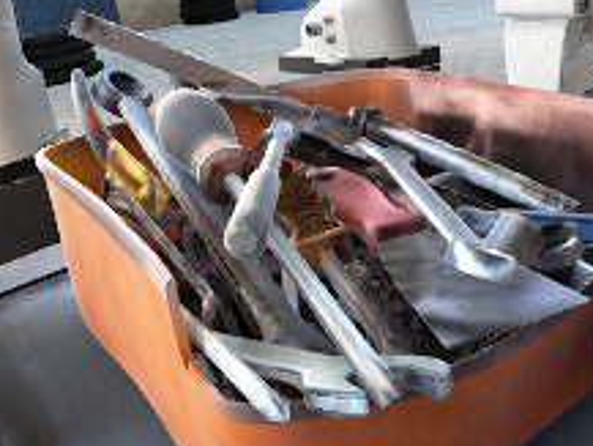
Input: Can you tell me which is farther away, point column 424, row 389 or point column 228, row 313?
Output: Point column 228, row 313
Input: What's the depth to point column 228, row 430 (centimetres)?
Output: About 21.1 cm
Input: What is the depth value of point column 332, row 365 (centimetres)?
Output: About 20.7 cm
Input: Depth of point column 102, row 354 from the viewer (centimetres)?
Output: About 37.3 cm
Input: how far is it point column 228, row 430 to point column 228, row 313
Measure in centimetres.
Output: About 12.0 cm
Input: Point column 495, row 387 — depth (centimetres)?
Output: About 23.5 cm
